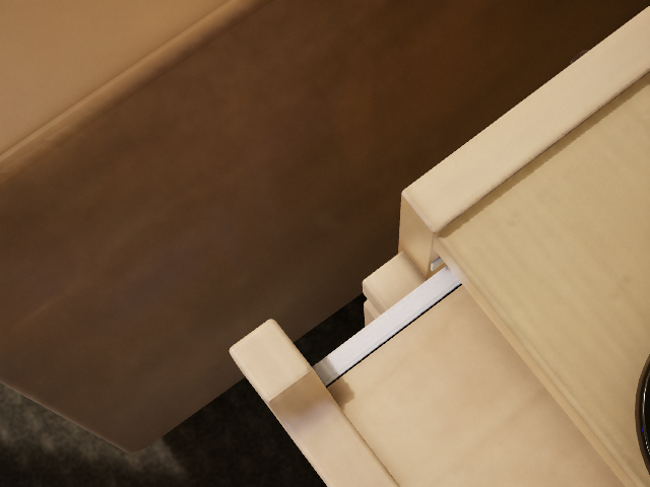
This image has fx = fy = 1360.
| 3D dist the surface at (x=329, y=396) to the surface at (x=191, y=14) | 14.9 cm |
| depth excess of the surface at (x=350, y=98) over the surface at (x=191, y=14) | 16.6 cm |
| the surface at (x=118, y=70) distance to camera | 49.3 cm |
| lens-to-surface at (x=74, y=28) distance | 49.7 cm |
| camera range gap the surface at (x=219, y=426) over the surface at (x=329, y=396) | 69.8 cm |
| camera range to the surface at (x=13, y=321) | 62.6 cm |
